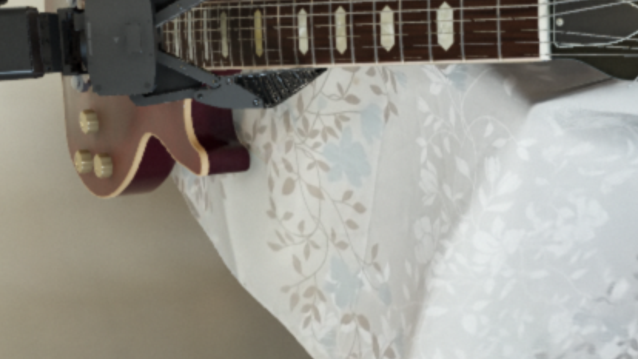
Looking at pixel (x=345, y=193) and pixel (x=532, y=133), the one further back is pixel (x=345, y=193).
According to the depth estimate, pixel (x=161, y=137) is 114.7 centimeters from the camera.
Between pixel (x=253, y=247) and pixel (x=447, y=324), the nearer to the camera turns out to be pixel (x=447, y=324).
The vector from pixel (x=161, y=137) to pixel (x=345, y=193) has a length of 20.8 centimeters.
